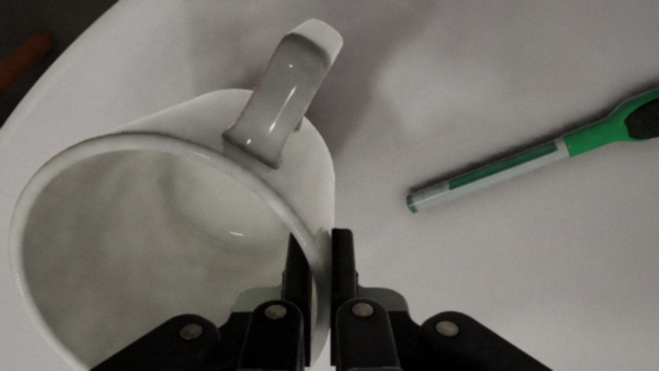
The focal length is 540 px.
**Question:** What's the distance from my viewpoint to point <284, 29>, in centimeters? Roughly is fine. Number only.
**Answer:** 24

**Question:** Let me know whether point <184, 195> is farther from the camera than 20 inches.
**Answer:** No.

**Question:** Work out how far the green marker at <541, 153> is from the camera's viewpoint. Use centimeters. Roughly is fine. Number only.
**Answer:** 24

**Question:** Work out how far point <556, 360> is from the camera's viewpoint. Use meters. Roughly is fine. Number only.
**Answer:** 0.29

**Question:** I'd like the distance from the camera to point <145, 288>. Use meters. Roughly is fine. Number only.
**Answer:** 0.20

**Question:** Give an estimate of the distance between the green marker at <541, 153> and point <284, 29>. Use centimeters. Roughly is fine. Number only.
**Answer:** 13

